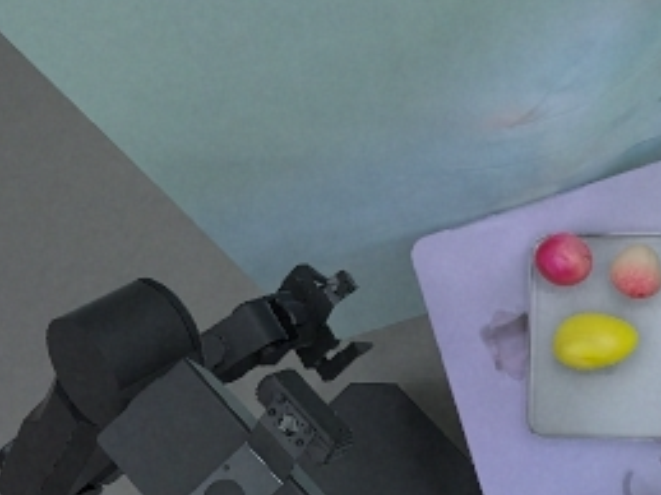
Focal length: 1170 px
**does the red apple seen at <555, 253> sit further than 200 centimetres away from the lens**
No.

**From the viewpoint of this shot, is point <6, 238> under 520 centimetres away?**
Yes.

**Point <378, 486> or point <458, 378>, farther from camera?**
Point <378, 486>.

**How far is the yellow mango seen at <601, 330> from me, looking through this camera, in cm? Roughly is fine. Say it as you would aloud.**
One hundred sixty centimetres.

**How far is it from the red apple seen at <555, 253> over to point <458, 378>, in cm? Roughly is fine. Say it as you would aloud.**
Twenty-three centimetres.

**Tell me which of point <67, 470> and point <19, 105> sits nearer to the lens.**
Point <67, 470>.

